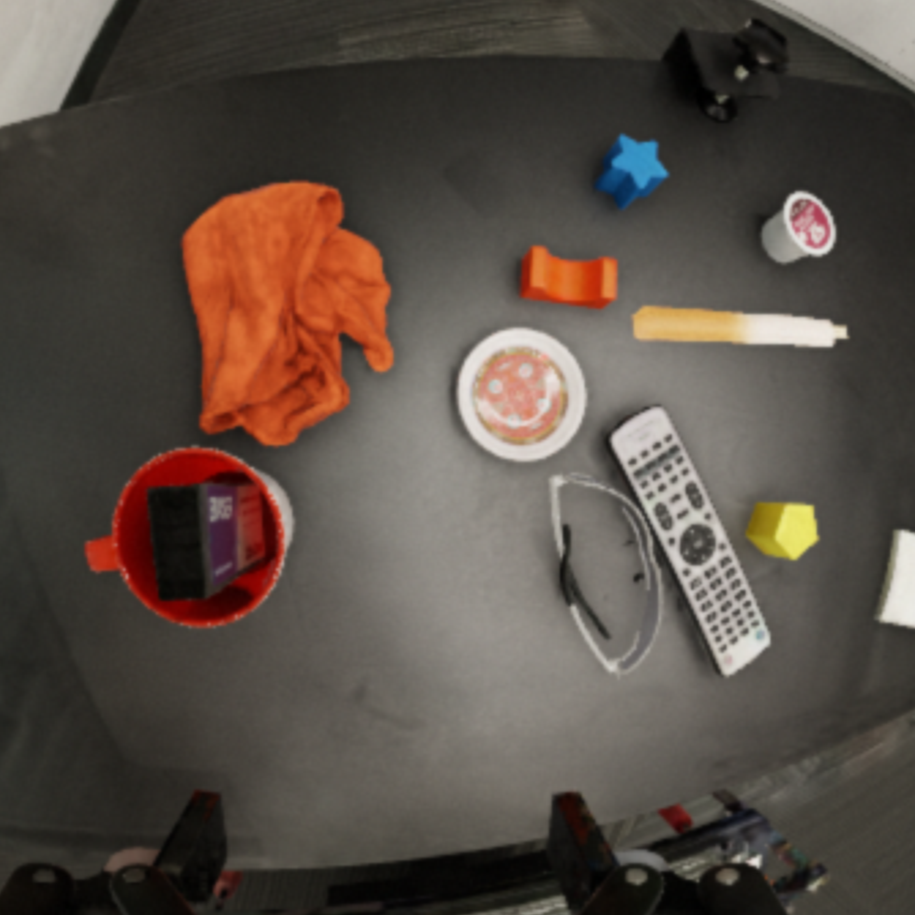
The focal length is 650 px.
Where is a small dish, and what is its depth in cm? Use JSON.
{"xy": [539, 383], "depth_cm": 42.9}
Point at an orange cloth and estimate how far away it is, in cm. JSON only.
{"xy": [323, 279], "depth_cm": 42.4}
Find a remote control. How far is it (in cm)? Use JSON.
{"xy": [659, 495], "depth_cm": 40.8}
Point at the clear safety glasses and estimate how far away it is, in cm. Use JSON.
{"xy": [632, 659], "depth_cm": 40.4}
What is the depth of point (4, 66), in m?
0.953
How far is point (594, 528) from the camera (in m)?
0.426
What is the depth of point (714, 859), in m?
0.418
